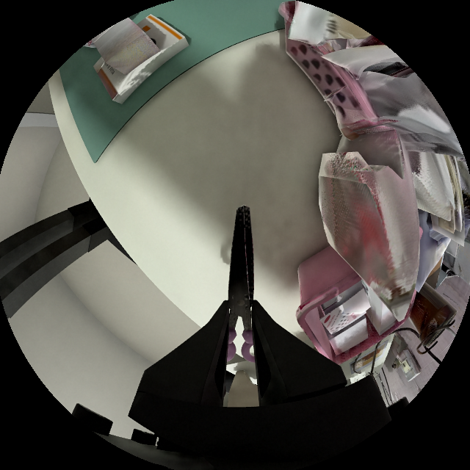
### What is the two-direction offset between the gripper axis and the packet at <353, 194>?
right 0.087 m, up 0.076 m

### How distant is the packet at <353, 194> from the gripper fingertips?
0.118 m

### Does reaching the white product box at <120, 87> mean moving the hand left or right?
left

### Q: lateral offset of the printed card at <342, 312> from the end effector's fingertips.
right 0.105 m

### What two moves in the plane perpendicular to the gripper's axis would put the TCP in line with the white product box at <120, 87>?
left 0.131 m, up 0.201 m

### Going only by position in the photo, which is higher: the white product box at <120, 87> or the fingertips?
the white product box at <120, 87>

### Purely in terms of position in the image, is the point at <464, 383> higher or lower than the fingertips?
lower

